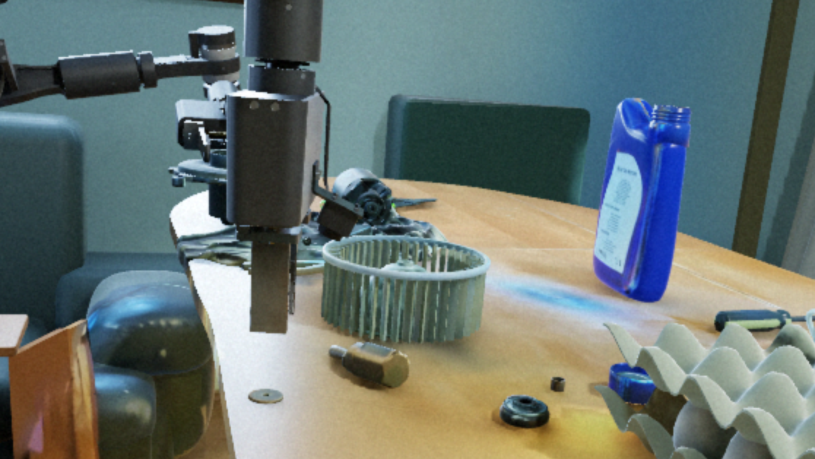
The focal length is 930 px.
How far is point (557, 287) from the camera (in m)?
1.036
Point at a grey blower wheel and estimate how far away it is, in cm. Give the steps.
Position in the image: (395, 296)
Opposite edges: (323, 281), (483, 297)
Span in the image = √((483 − 323)² + (297 − 281)²) = 161 px
True span ≈ 14.1 cm
Depth = focal length × true span ÷ span in the image = 930 × 14.1 ÷ 161 = 81.4 cm
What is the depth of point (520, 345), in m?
0.813
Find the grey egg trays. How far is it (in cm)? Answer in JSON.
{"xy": [780, 431], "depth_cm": 46.7}
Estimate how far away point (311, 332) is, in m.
0.797
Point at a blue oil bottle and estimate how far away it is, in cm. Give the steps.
Position in the image: (633, 228)
Opposite edges: (627, 296), (653, 108)
Span in the image = √((653 − 627)² + (296 − 108)²) = 190 px
True span ≈ 20.0 cm
Depth = focal length × true span ÷ span in the image = 930 × 20.0 ÷ 190 = 97.9 cm
